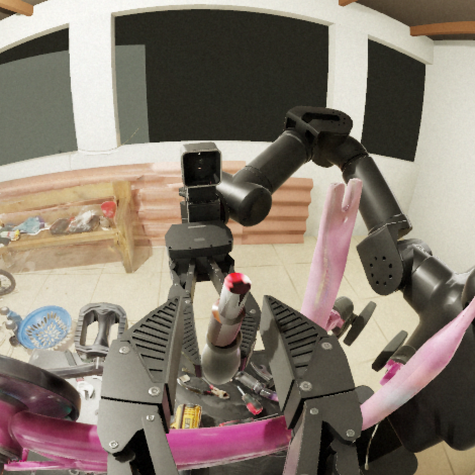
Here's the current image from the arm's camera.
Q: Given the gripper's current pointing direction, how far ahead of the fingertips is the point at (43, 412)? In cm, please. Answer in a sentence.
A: Projected onto the approach axis, the distance from the fingertips to the point at (43, 412) comes to 1.3cm.
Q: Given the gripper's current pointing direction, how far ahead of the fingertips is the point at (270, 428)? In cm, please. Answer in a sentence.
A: Projected onto the approach axis, the distance from the fingertips to the point at (270, 428) comes to 2.9cm.
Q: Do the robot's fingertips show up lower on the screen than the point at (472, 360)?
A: No.
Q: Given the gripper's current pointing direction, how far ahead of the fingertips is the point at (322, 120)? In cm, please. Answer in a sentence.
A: Projected onto the approach axis, the distance from the fingertips to the point at (322, 120) comes to 34.6cm.
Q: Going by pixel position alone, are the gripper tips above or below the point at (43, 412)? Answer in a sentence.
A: The gripper tips appear above the point at (43, 412) in the camera image.
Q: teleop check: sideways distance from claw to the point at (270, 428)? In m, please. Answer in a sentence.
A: The left-right offset of the point at (270, 428) with respect to the end effector is 0.067m to the right.
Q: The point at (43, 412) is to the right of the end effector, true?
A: no
